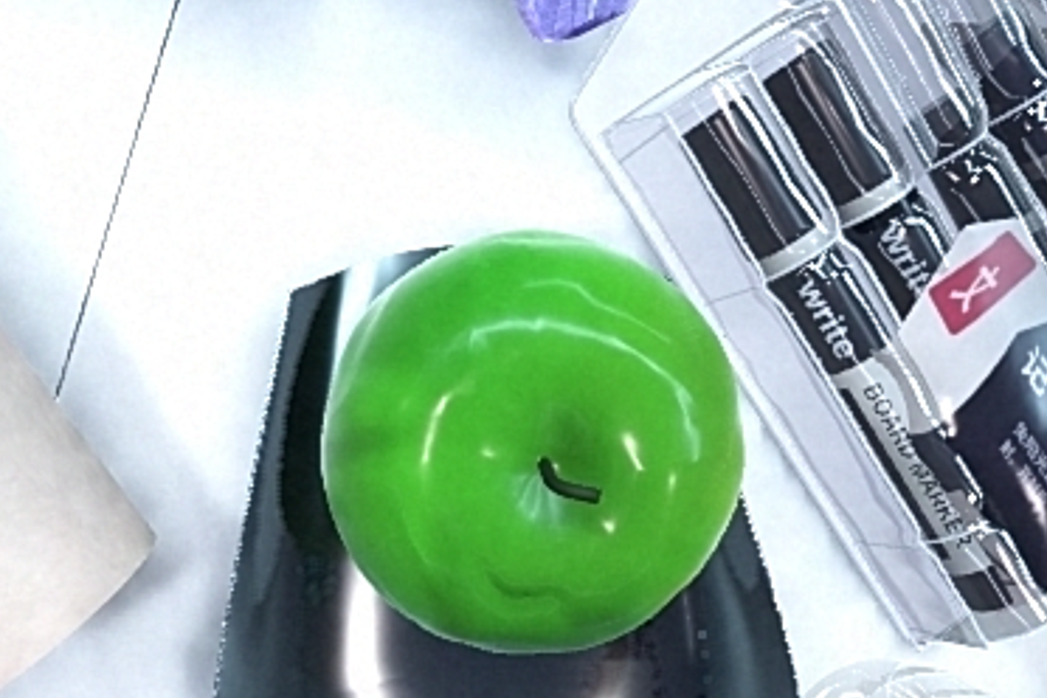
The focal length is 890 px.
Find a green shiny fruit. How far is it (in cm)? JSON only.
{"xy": [606, 401], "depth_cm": 14.9}
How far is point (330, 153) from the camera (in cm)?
21.0
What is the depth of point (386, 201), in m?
0.213
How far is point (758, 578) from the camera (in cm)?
19.7
